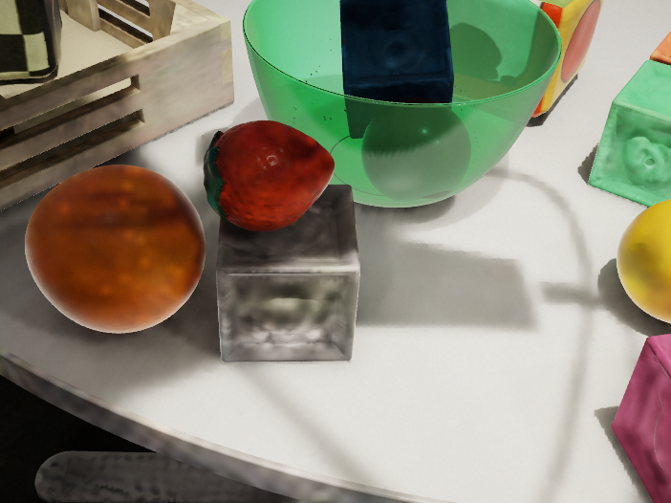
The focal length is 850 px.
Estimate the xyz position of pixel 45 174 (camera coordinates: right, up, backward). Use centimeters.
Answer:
(-14.7, 3.9, -42.8)

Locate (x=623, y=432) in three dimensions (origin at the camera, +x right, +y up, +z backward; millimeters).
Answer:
(111, -70, -327)

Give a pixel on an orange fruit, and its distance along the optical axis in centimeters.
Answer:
(118, 280), 31.8 centimeters

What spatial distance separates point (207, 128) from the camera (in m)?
0.48

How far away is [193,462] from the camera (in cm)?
32.9

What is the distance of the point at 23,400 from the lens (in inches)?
49.20

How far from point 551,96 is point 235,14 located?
23.7 cm

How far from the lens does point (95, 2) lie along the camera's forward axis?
1.793 feet

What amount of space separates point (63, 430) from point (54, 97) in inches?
35.62

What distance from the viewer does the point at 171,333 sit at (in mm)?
363

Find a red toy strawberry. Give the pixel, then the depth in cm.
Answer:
(292, 175), 31.1 cm

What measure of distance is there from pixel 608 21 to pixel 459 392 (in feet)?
1.23

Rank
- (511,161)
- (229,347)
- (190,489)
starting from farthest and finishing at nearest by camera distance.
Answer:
1. (190,489)
2. (511,161)
3. (229,347)

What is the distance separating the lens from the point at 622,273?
0.37 m

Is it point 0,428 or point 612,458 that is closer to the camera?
point 612,458

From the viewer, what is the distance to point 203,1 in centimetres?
60.9

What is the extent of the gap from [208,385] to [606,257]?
0.20 metres

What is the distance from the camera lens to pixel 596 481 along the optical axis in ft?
1.04

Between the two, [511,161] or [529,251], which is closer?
[529,251]
